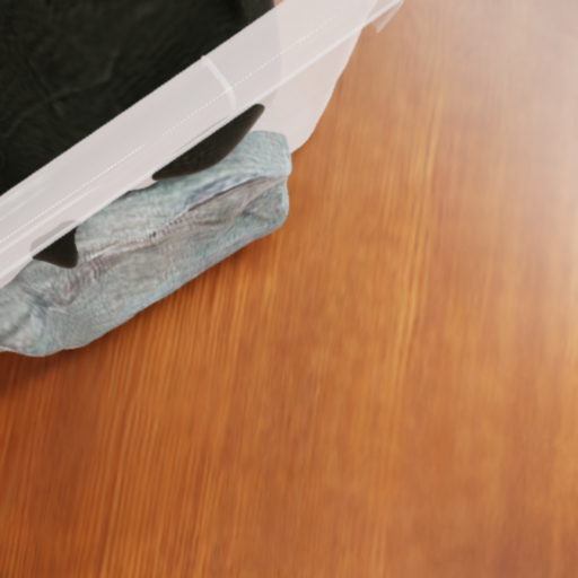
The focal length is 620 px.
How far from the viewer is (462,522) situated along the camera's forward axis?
0.235 metres

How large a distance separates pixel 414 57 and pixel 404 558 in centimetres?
19.8

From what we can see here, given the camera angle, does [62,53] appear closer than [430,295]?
Yes

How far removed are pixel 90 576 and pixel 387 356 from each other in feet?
0.450

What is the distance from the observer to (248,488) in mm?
233

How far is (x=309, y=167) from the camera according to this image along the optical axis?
24.8 centimetres

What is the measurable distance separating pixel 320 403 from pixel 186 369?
0.053m

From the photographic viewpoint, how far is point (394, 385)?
24.0cm

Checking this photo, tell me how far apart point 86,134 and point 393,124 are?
0.140 m

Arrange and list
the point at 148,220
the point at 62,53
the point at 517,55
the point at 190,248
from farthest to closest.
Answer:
1. the point at 517,55
2. the point at 190,248
3. the point at 148,220
4. the point at 62,53

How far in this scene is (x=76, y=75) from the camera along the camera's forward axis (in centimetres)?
14.7

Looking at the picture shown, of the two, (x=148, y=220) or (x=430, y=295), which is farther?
(x=430, y=295)

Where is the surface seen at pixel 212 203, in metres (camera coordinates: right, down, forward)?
(-0.022, -0.024, 0.176)

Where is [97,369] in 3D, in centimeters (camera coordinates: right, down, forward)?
(-7.3, 3.1, 23.6)

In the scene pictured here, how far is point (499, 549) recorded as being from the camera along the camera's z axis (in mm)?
235

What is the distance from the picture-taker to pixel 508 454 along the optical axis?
0.239m

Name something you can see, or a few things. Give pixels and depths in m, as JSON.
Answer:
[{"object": "clear plastic container", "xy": [120, 152], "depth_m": 0.105}, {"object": "folded light blue jeans", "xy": [64, 306], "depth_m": 0.186}]

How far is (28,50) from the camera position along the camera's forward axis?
14.0 centimetres
